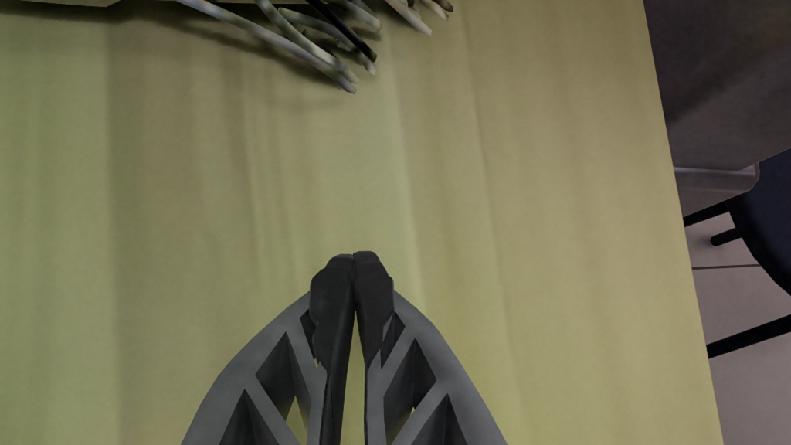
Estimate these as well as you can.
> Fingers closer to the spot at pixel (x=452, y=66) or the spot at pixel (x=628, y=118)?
spot at pixel (x=452, y=66)
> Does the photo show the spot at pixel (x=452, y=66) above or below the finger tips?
above
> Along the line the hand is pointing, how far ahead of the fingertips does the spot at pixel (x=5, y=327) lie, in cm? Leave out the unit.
3
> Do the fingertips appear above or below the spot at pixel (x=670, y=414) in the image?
above
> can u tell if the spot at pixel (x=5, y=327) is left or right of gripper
left
